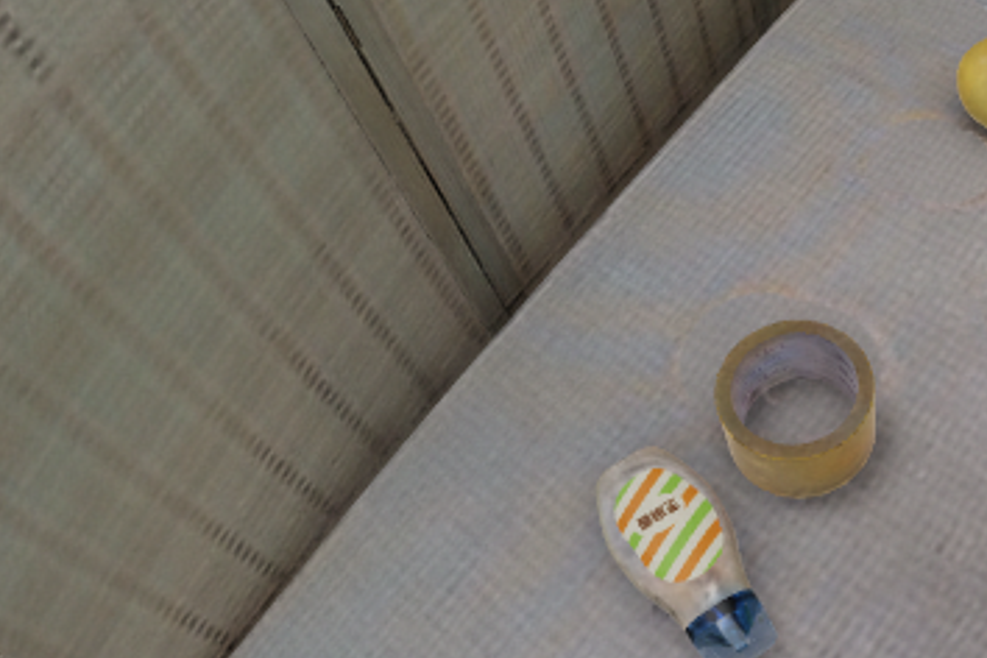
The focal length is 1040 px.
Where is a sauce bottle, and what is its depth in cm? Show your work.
Location: (664, 522)
Opposite edges: (625, 571), (724, 509)
Size in pixels = sqrt((724 - 625)^2 + (571 - 509)^2) = 117 px
Actual size: about 6.9 cm
Depth = focal length * actual size / size in pixels = 1040 * 6.9 / 117 = 61.3 cm
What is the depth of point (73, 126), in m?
0.487
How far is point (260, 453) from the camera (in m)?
0.720
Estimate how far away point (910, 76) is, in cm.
76.1
